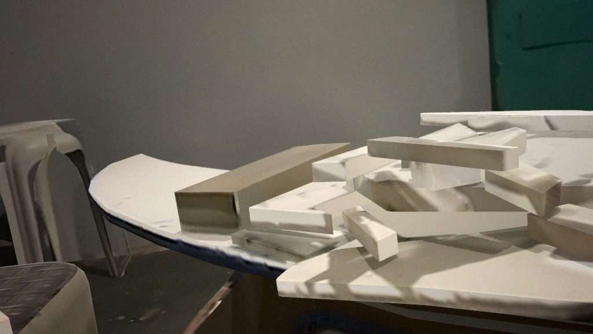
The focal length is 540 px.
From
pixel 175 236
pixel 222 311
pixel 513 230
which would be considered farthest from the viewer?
pixel 175 236

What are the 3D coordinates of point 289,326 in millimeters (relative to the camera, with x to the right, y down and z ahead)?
(-5, 120, 405)

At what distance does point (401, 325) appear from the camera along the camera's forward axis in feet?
1.260

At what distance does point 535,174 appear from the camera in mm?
270

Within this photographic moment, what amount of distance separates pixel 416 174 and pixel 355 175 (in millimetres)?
40

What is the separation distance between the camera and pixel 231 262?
343 mm

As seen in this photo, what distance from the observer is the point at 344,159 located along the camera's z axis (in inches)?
13.21

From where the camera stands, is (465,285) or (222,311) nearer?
(465,285)

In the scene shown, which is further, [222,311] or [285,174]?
[285,174]

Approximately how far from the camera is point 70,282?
34.6 cm

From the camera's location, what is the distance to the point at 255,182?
378 millimetres

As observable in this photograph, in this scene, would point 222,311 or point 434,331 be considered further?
point 434,331

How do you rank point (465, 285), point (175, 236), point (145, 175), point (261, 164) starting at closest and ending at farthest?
point (465, 285), point (175, 236), point (261, 164), point (145, 175)

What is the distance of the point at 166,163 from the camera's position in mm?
726

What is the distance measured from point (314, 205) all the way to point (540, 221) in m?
0.134

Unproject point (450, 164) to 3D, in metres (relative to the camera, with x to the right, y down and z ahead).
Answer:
(0.080, -0.001, 0.279)

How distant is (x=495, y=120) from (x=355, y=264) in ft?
0.753

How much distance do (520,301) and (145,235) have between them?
1.012 ft

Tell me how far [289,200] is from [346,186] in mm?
50

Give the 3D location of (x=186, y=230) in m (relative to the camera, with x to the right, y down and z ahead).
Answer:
(-0.079, 0.045, 0.385)

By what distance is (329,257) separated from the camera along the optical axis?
27.9cm

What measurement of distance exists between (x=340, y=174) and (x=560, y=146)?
0.182 meters

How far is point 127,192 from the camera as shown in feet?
1.848
